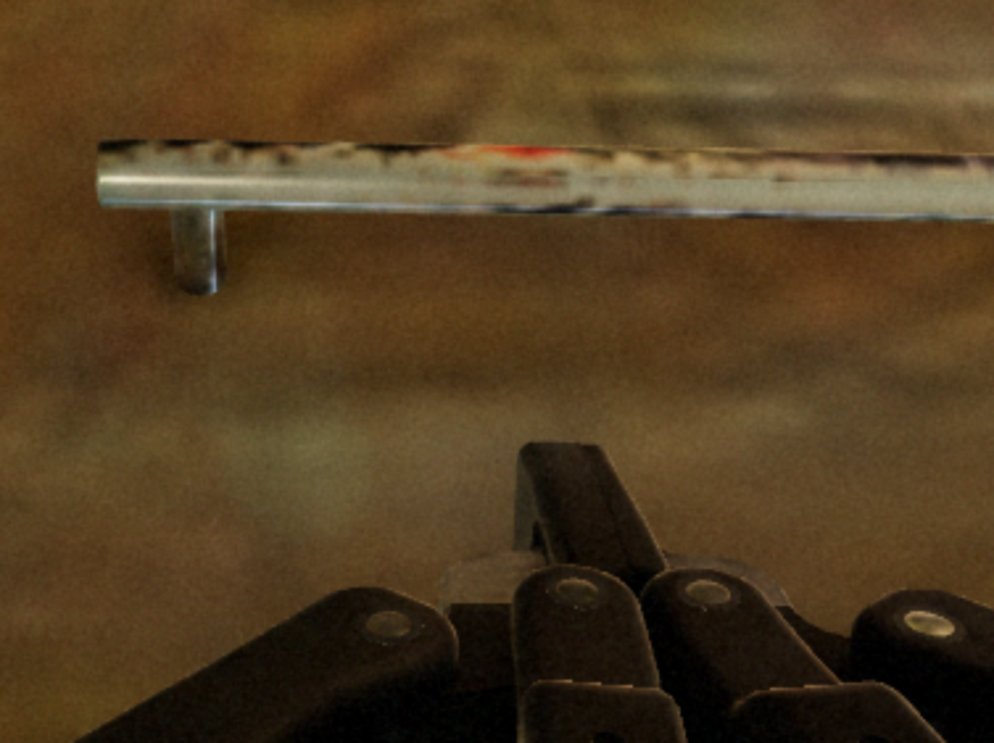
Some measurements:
Point (x=613, y=443) sits 5.6 cm from the gripper's fingertips.
